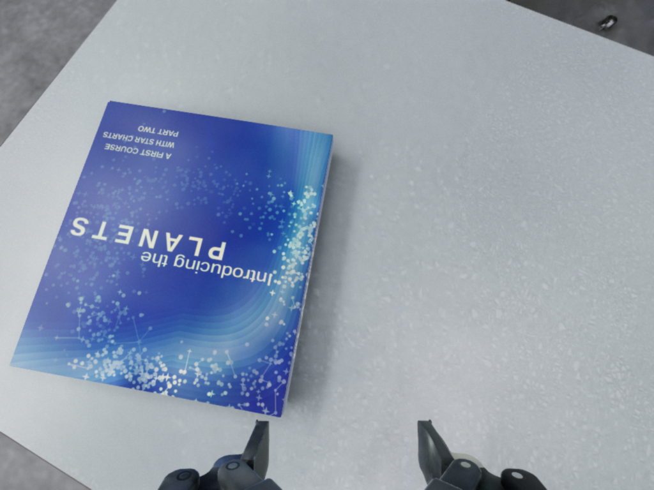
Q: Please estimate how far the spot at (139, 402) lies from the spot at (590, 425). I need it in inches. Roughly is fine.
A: 15 inches
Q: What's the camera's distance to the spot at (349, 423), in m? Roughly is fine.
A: 0.26 metres
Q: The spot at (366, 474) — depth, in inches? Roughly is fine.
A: 10 inches
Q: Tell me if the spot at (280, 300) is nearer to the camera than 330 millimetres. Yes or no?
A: yes
